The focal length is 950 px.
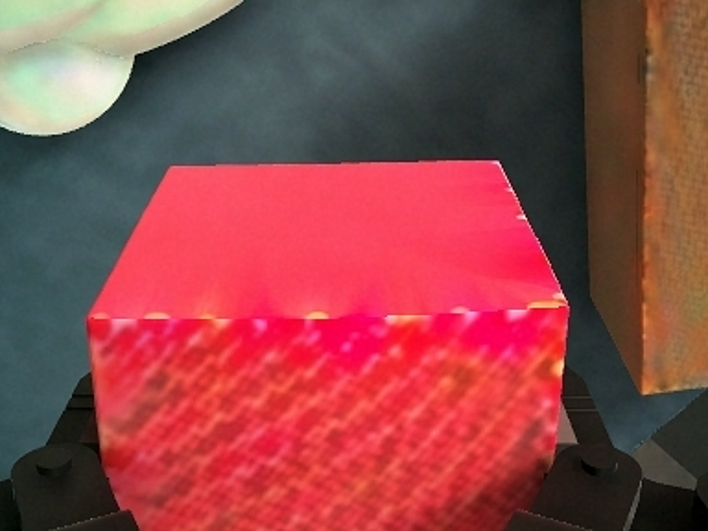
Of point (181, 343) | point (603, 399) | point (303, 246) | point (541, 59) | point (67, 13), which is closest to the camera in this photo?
point (181, 343)

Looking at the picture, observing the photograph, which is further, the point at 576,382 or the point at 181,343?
the point at 576,382

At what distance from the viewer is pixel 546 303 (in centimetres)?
13.3

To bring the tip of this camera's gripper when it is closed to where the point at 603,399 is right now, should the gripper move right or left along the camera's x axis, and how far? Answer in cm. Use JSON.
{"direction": "right", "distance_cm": 8.8}

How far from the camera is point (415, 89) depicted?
0.280m

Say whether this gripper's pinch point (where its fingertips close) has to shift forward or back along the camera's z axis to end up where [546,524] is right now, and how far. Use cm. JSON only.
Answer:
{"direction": "back", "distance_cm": 6.3}

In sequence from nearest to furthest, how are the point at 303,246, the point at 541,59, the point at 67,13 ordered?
the point at 303,246 → the point at 67,13 → the point at 541,59

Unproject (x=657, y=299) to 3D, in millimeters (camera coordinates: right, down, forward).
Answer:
(76, 9, 240)

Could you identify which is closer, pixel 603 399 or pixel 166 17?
pixel 166 17

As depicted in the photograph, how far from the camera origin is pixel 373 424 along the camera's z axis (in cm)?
13.8

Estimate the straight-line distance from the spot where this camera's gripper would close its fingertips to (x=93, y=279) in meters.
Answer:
0.149

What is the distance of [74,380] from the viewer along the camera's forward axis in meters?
0.318

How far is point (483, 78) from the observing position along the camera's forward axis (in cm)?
27.9

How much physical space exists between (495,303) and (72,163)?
0.625 ft

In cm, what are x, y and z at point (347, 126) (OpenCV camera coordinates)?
(-0.2, -4.1, 28.4)

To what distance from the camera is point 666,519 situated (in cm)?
13.2

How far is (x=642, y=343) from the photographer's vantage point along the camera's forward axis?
0.245 metres

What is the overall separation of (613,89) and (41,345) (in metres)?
0.195

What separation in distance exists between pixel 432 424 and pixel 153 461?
0.041 m

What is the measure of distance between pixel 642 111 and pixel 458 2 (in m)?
0.073

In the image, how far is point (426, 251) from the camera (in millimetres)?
151

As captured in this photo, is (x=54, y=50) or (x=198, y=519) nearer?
(x=198, y=519)

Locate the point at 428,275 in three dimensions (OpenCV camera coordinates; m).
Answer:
(0.011, 0.002, 0.143)

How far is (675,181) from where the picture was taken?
228 millimetres

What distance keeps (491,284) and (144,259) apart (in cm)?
5.4

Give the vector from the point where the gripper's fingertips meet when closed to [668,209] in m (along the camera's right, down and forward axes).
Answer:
(0.080, -0.036, 0.052)

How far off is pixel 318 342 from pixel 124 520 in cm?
3.5
